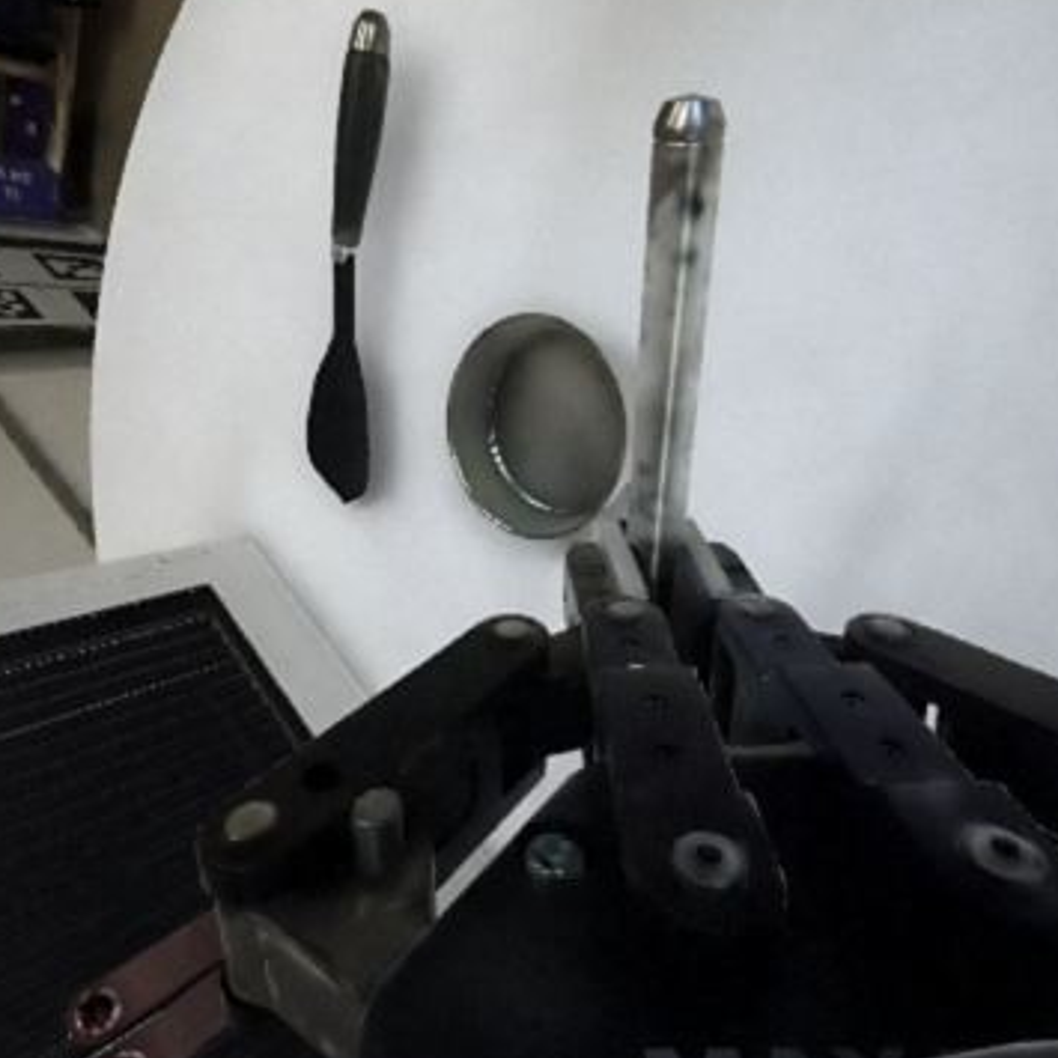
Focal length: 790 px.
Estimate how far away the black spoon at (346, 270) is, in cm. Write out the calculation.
Real size ≈ 23.3 cm
Edge pixels: (335, 491), (361, 12)
Apparent size = √((361 − 335)² + (491 − 12)²) = 480 px
Depth = focal length × real size / apparent size = 790 × 23.3 / 480 = 38.3 cm
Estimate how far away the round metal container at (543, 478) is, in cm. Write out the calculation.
Real size ≈ 9.4 cm
Edge pixels: (540, 313), (540, 539)
Apparent size = 539 − 313 = 226 px
Depth = focal length × real size / apparent size = 790 × 9.4 / 226 = 32.9 cm
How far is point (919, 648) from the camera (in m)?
0.112
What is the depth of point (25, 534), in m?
1.063
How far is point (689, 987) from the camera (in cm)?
6.5
